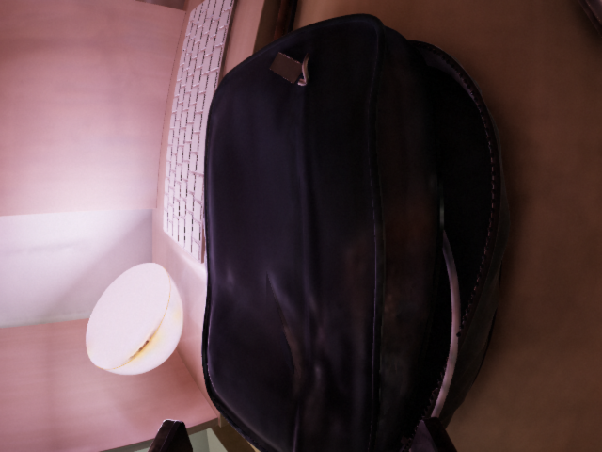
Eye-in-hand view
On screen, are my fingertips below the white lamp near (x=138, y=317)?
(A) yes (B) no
A

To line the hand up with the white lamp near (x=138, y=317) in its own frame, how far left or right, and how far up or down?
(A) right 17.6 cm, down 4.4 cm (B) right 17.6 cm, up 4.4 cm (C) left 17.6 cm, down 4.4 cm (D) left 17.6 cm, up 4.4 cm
C

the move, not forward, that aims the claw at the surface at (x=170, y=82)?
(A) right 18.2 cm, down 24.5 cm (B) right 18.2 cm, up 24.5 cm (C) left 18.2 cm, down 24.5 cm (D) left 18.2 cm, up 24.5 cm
D

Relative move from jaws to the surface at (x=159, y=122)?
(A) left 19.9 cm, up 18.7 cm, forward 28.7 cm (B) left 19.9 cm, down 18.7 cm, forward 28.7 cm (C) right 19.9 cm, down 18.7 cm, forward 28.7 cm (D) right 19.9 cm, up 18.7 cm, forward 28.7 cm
A

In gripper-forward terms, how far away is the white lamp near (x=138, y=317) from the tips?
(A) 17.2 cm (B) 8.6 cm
A

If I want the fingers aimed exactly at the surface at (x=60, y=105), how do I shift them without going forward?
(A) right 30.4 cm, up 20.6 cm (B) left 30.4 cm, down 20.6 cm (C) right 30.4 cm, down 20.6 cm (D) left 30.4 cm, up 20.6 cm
D

